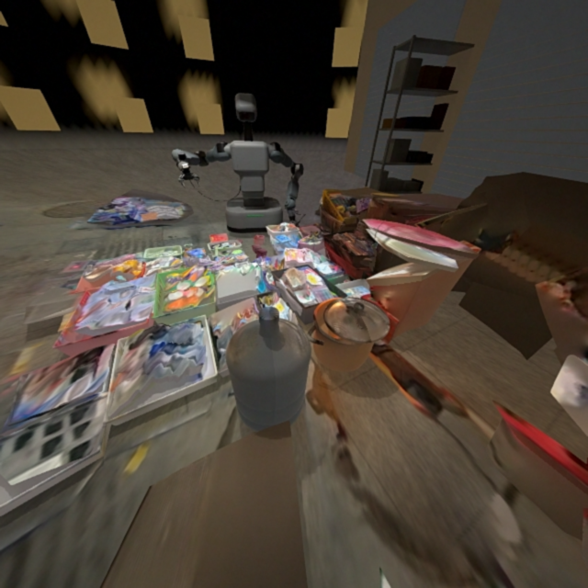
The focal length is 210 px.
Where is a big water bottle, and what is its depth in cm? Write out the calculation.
Pixel: (256, 369)
Edge pixels: (230, 377), (310, 358)
Apparent size = √((310 - 230)² + (377 - 358)²) = 82 px
Actual size ≈ 24.7 cm
Depth = focal length × actual size / apparent size = 210 × 24.7 / 82 = 63.3 cm
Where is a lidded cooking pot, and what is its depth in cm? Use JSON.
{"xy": [344, 332], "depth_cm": 83.7}
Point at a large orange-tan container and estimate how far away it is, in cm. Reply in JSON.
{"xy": [407, 297], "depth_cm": 92.3}
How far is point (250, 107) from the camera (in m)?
1.53
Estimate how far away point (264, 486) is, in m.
0.54
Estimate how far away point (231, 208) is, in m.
2.08
